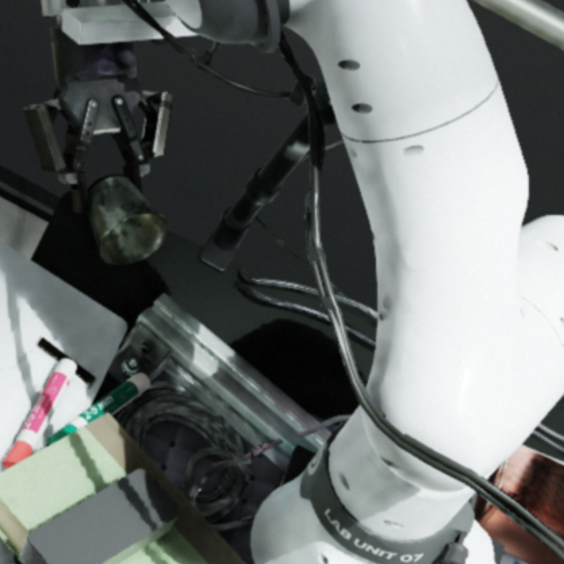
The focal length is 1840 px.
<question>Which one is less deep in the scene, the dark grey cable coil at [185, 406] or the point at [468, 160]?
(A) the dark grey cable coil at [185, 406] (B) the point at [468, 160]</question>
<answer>B</answer>
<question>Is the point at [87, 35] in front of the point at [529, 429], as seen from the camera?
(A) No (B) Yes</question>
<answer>A</answer>
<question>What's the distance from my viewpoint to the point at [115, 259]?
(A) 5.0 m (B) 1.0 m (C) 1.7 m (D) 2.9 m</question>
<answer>C</answer>
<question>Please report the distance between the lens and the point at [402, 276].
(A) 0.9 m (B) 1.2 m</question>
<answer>B</answer>
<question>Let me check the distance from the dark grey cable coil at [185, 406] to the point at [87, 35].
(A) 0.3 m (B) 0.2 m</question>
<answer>A</answer>
